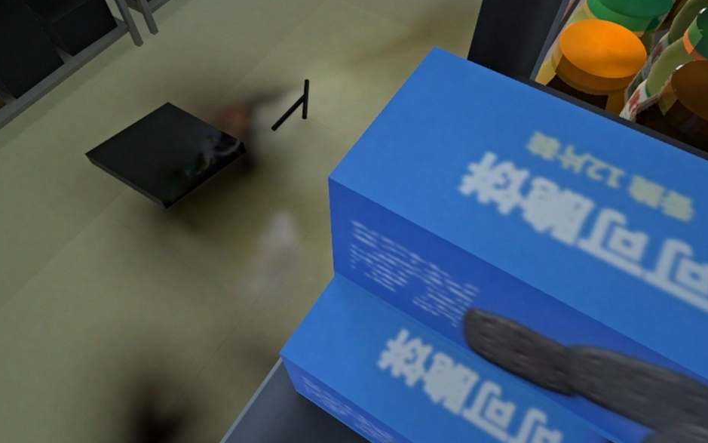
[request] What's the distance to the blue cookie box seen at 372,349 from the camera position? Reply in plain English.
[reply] The camera is 0.137 meters from the blue cookie box seen at 372,349.
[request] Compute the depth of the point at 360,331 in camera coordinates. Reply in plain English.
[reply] Estimated at 0.140 meters.
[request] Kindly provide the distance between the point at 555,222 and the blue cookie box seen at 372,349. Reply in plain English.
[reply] Approximately 0.064 meters.
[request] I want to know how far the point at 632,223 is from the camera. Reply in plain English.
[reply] Estimated at 0.099 meters.
